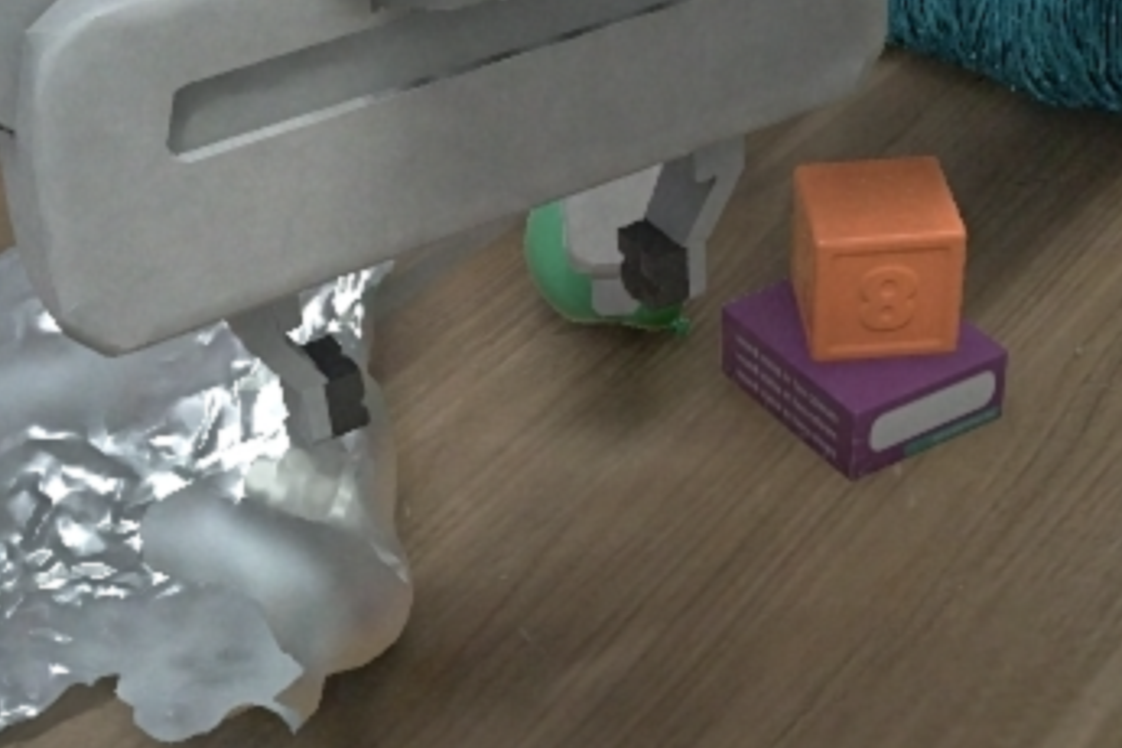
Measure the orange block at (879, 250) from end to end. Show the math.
Real size: about 7.4 cm
Edge pixels: (879, 160), (879, 356)
Size in the image = 356 - 160 = 196 px
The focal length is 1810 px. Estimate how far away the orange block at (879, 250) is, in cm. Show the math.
Depth = focal length * real size / size in the image = 1810 * 7.4 / 196 = 68.3 cm
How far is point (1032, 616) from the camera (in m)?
0.601
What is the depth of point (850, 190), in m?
0.667
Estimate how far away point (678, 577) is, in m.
0.632
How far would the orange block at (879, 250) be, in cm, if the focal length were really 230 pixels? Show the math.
Depth = focal length * real size / size in the image = 230 * 7.4 / 196 = 8.7 cm
